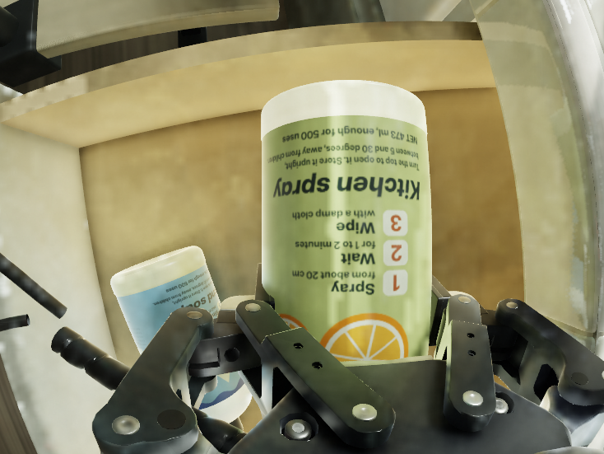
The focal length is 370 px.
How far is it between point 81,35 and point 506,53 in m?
0.331

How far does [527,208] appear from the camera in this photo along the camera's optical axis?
0.500 feet

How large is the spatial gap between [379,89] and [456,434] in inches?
4.05

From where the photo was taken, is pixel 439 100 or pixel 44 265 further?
pixel 439 100

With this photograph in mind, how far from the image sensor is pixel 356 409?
6.7cm

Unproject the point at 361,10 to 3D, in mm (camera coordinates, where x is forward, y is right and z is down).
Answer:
(346, 68, -228)

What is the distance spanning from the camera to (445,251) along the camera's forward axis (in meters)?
0.292

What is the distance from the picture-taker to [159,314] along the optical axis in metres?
0.208

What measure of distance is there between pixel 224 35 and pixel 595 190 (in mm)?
1076

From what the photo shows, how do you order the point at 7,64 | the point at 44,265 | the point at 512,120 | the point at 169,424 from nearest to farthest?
the point at 169,424 < the point at 512,120 < the point at 44,265 < the point at 7,64

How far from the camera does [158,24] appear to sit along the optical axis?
0.275 meters

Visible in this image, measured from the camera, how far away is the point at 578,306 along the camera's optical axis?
12.2 centimetres

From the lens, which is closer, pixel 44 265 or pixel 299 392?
pixel 299 392

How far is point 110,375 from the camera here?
0.331 feet

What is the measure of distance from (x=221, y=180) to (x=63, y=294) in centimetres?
14.2

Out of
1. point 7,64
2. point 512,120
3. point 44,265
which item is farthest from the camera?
point 7,64

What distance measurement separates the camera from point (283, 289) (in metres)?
0.123

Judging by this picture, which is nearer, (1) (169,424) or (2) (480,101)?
(1) (169,424)

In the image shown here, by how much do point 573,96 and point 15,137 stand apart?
283mm

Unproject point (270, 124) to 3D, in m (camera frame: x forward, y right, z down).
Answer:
(0.131, -0.011, -0.037)

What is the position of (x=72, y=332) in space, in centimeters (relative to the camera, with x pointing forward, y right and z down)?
(10.9, -7.9, 3.7)

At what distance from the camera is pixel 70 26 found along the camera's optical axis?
0.855 feet

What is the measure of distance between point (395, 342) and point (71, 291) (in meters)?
0.218
